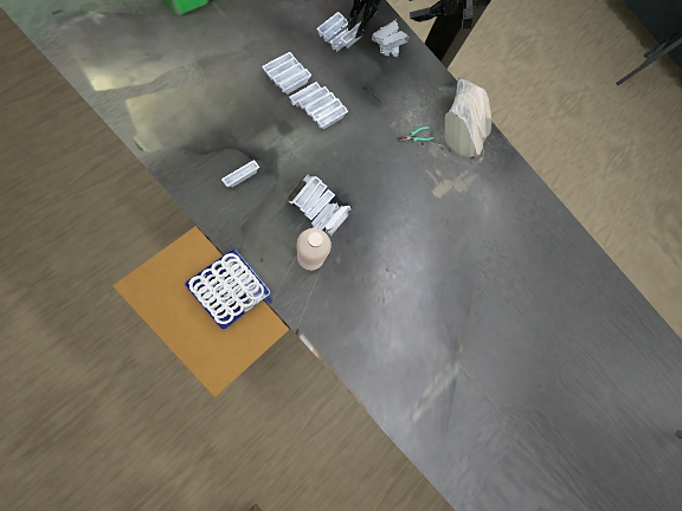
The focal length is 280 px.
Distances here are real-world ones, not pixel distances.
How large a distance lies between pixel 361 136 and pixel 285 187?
0.391 metres

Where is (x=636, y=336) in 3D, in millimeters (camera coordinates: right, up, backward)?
(1372, -377, -1238)

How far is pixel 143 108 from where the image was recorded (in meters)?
1.088

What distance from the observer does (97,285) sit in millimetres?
1825

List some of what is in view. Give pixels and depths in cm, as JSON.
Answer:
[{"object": "blue tray", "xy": [236, 252], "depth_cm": 105.0}, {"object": "beige bottle", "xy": [315, 245], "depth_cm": 76.1}, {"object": "plastic-wrapped block", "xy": [470, 115], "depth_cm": 116.4}]

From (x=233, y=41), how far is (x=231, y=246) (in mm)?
841

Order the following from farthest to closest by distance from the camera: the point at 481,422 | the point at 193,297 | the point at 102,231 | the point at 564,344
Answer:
the point at 102,231
the point at 564,344
the point at 481,422
the point at 193,297

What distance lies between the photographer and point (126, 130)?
3.501ft

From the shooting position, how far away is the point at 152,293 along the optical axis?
0.996 m

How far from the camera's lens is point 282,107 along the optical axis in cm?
116.5

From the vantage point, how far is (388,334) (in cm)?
108.3

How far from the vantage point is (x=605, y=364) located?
46.98 inches

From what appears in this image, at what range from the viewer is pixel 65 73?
1.069 metres

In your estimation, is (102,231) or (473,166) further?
(102,231)

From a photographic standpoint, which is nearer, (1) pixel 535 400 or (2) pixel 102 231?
(1) pixel 535 400

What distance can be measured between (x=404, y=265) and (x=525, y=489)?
3.228ft

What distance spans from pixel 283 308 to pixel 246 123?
2.386 ft

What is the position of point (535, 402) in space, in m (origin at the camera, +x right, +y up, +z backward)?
(0.801, -0.606, -1.122)
